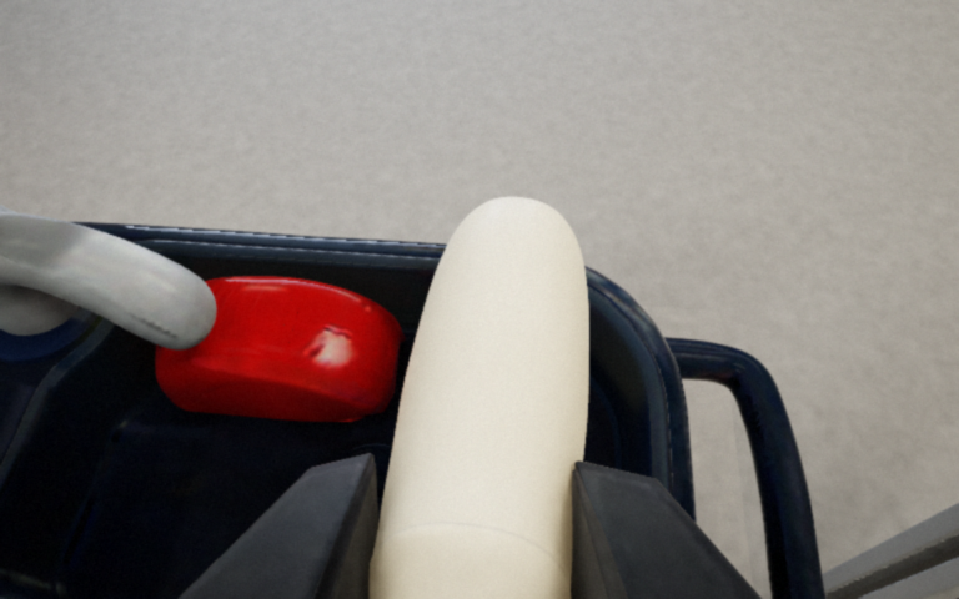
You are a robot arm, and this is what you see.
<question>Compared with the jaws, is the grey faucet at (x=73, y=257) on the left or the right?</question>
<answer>Left, no doubt.</answer>
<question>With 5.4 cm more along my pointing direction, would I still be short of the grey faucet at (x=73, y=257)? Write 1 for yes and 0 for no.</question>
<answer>0</answer>
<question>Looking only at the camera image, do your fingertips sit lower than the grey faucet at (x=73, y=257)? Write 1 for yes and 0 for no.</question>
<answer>1.</answer>
